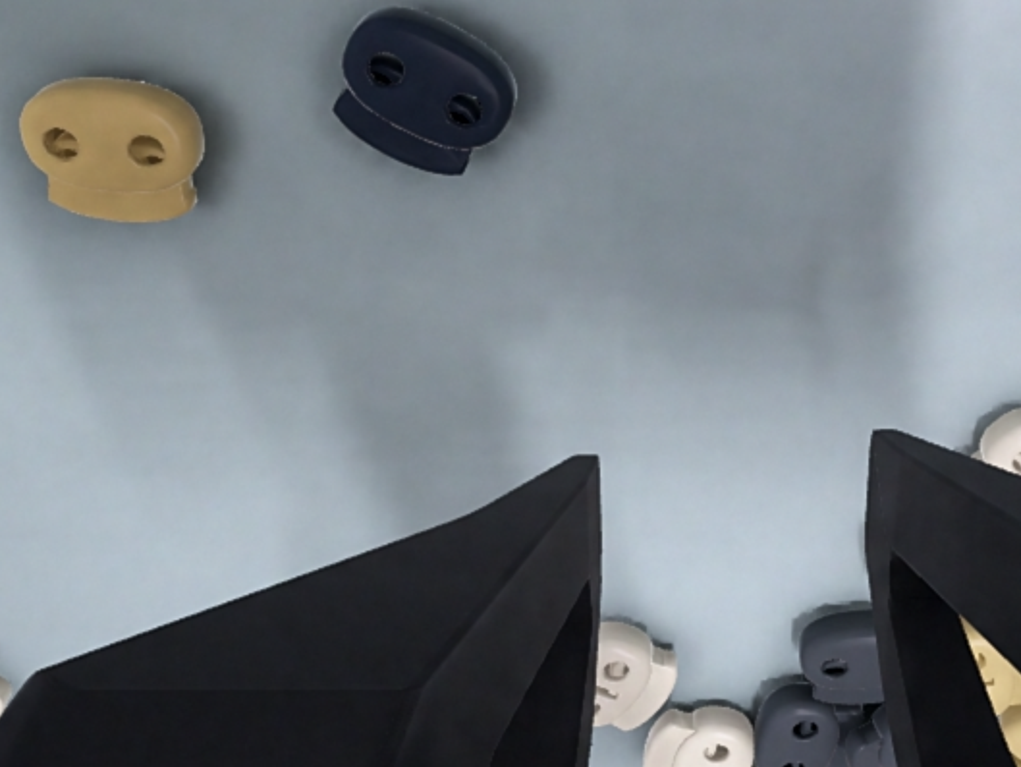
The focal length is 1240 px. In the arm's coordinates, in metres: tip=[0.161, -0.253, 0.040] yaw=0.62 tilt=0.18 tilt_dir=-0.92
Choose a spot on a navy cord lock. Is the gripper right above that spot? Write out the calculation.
Navy cord lock: at (444, 118)
Going straight down, the gripper lands at: (723, 316)
Error right in the image ≈ -0.032 m
Error up in the image ≈ 0.031 m
Image right, in the arm's axes = (cos(yaw), sin(yaw)) = (cos(0.62), sin(0.62)) = (0.814, 0.581)
Image up, in the arm's axes = (-sin(yaw), cos(yaw)) = (-0.581, 0.814)
Move = error right × image right + error up × image up = -0.032 × (0.814, 0.581) + 0.031 × (-0.581, 0.814) = (-0.044, 0.007) m
Goal = tip + move = (0.161, -0.253) + (-0.044, 0.007) = (0.117, -0.246) m
Distance to move = √((-0.044)² + 0.007²) = 0.045 m
Lined up (within 0.02 m)? 0.045 ≥ 0.02, so no
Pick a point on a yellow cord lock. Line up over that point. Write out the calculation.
Yellow cord lock: at (83, 140)
Going straight down, the gripper lands at: (723, 316)
Error right in the image ≈ -0.072 m
Error up in the image ≈ 0.028 m
Image right, in the arm's axes = (cos(yaw), sin(yaw)) = (cos(0.62), sin(0.62)) = (0.814, 0.581)
Image up, in the arm's axes = (-sin(yaw), cos(yaw)) = (-0.581, 0.814)
Move = error right × image right + error up × image up = -0.072 × (0.814, 0.581) + 0.028 × (-0.581, 0.814) = (-0.075, -0.019) m
Goal = tip + move = (0.161, -0.253) + (-0.075, -0.019) = (0.086, -0.272) m
Distance to move = √((-0.075)² + (-0.019)²) = 0.077 m
Lined up to begin with (within 0.02 m)? 0.077 ≥ 0.02, so no
